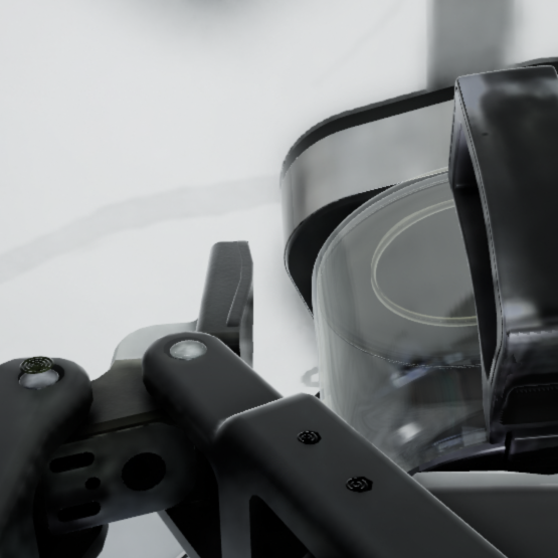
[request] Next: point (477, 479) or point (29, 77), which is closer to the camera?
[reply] Point (477, 479).
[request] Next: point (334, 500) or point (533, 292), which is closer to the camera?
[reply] Point (334, 500).
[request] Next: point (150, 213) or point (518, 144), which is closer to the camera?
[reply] Point (518, 144).
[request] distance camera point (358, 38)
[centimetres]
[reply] 31.8 centimeters.
